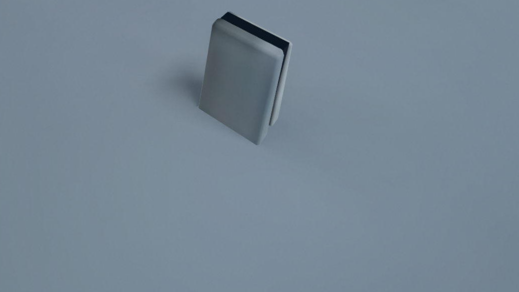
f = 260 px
Q: Could you tell me the width of the grey block located at x=256, y=100, in cm?
A: About 4.0 cm.
Q: What's the z-distance of the grey block located at x=256, y=100 from the camera, in cm?
A: About 12.1 cm.
